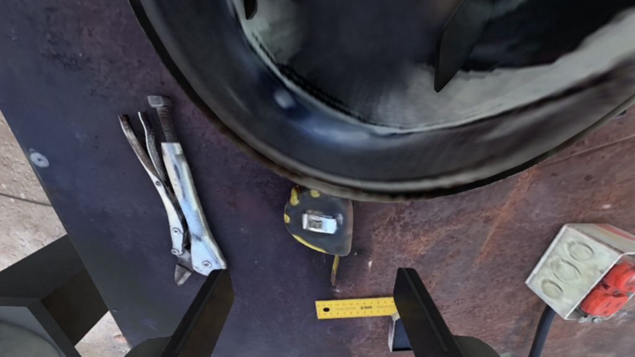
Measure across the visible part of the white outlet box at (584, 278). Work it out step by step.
Real size ≈ 11.7 cm
Endpoints: (560, 315), (619, 229)
Apparent size = √((619 - 560)² + (315 - 229)²) = 104 px
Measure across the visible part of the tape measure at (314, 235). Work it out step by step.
Real size ≈ 6.8 cm
Endpoints: (286, 227), (350, 245)
Apparent size = √((350 - 286)² + (245 - 227)²) = 66 px
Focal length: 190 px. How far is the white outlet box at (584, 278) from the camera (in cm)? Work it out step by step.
Depth = focal length × real size / apparent size = 190 × 11.7 / 104 = 21.4 cm
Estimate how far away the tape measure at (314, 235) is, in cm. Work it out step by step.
Depth = focal length × real size / apparent size = 190 × 6.8 / 66 = 19.6 cm
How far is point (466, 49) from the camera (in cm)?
12.9
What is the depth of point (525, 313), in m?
0.297
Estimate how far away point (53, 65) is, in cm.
16.0
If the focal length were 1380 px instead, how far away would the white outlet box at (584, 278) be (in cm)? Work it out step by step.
Depth = focal length × real size / apparent size = 1380 × 11.7 / 104 = 155.2 cm
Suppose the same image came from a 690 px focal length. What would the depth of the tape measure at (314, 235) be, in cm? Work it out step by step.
Depth = focal length × real size / apparent size = 690 × 6.8 / 66 = 71.1 cm
